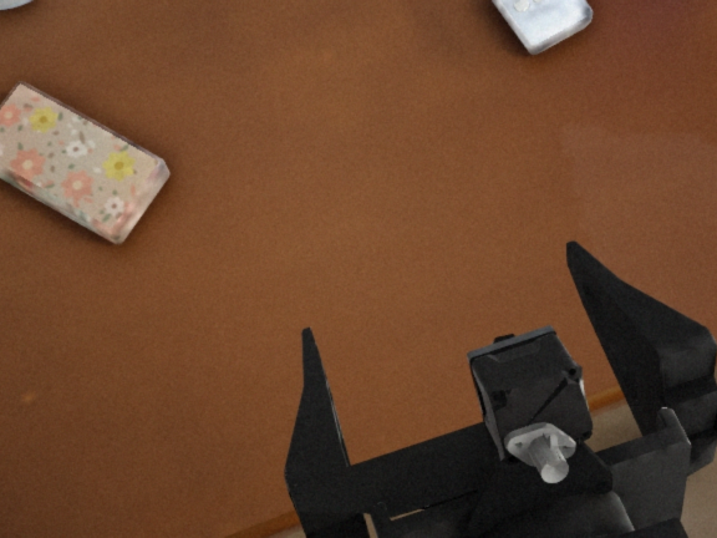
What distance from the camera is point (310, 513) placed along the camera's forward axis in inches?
16.22

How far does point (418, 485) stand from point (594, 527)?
0.06 meters

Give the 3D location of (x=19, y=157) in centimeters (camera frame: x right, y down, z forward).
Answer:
(-19.6, -6.5, 75.5)

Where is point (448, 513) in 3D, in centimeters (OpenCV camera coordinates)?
(2.8, 7.5, 40.4)

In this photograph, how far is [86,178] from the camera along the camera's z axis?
74.8cm

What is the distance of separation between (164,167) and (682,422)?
0.39 m

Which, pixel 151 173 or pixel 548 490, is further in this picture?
pixel 151 173

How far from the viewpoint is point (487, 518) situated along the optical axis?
40.2 cm

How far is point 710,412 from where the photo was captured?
17.70 inches

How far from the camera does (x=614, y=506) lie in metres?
0.41

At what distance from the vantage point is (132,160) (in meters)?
0.75

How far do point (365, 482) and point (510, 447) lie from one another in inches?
3.18

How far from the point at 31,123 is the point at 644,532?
48.7 cm

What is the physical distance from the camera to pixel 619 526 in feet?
1.34

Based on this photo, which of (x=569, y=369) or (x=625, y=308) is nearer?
(x=569, y=369)

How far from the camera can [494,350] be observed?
359mm

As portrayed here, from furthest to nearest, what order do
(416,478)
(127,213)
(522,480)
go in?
1. (127,213)
2. (416,478)
3. (522,480)
